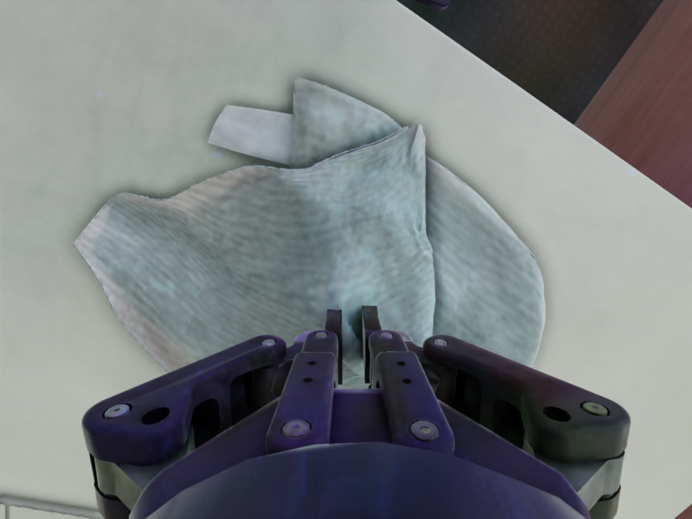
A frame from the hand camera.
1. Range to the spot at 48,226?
Approximately 19.7 cm.
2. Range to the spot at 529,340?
Approximately 20.0 cm.
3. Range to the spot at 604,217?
Approximately 20.0 cm.
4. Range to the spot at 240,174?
Approximately 16.6 cm.
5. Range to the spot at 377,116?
Approximately 17.1 cm.
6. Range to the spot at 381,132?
Approximately 17.5 cm.
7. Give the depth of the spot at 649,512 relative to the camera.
Looks like 27.5 cm.
